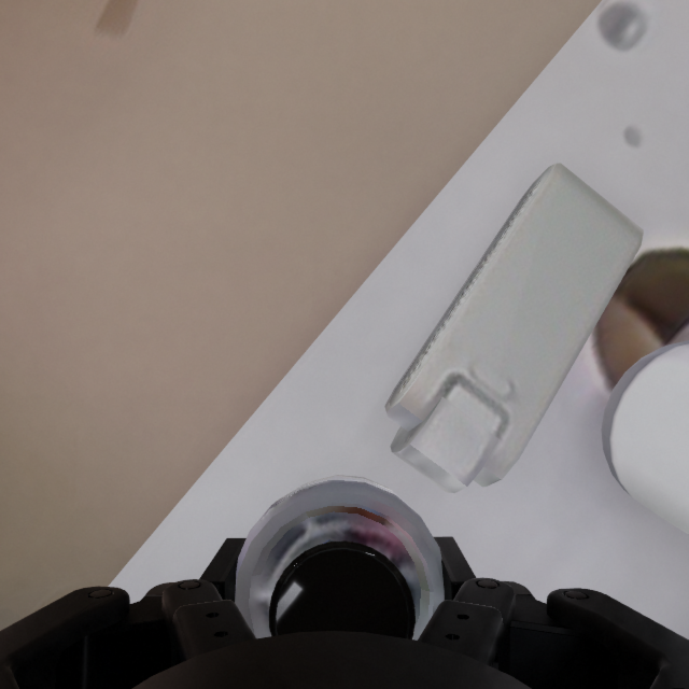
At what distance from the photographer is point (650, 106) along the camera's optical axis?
0.733ft

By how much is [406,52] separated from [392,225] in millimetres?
75

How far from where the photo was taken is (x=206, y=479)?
0.22 m

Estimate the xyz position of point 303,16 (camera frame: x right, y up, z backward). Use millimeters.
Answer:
(-18, 140, -268)

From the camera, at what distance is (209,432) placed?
0.859 ft

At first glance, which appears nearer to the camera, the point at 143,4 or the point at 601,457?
the point at 601,457

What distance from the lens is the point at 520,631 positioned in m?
0.13

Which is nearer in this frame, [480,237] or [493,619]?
[493,619]

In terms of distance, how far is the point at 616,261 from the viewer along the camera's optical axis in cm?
19.4

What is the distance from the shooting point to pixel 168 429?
26.2 cm

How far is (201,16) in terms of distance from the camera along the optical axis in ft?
0.88

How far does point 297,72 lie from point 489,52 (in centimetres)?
8.2

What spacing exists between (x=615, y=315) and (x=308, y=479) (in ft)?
0.40

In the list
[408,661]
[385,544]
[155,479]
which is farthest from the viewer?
[155,479]

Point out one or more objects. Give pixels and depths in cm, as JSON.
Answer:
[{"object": "white fan", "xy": [475, 383], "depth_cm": 17.5}]

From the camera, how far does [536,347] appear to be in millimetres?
182

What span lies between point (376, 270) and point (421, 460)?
0.254ft

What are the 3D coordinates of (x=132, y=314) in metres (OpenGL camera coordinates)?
(-0.089, 0.013, -0.264)
